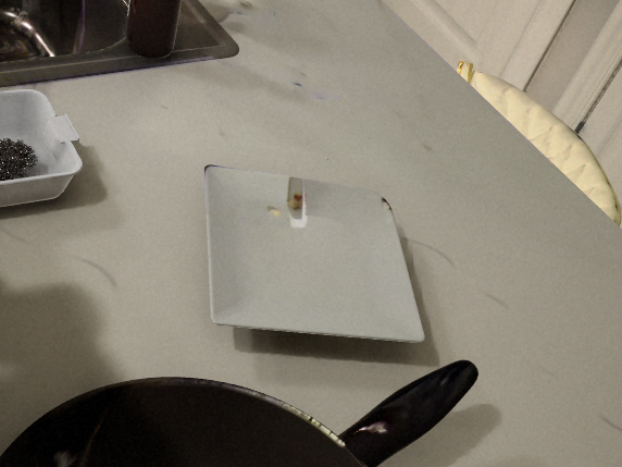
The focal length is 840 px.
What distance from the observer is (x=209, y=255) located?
74.6cm

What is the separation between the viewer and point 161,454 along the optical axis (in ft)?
2.09

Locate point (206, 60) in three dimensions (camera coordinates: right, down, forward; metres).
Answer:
(-0.128, -0.211, 1.039)

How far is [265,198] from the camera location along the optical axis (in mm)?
835

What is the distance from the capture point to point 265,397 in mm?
644

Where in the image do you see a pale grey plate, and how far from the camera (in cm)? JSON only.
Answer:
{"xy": [314, 250], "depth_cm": 80.7}

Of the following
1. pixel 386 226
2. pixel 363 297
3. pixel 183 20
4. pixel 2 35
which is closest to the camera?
pixel 363 297

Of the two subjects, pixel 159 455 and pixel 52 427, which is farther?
pixel 159 455

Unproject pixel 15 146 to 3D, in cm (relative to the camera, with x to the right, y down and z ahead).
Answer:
(-27.5, -8.1, 79.7)

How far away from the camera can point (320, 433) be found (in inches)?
25.10

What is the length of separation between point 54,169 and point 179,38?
12.08 inches

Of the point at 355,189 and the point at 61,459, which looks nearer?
the point at 61,459

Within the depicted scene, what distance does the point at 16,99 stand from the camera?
0.83 m

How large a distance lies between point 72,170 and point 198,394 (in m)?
0.27

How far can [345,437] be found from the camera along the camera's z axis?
0.64 m

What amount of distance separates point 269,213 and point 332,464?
0.912 ft

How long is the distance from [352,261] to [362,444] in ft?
0.73

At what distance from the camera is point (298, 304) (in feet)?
2.46
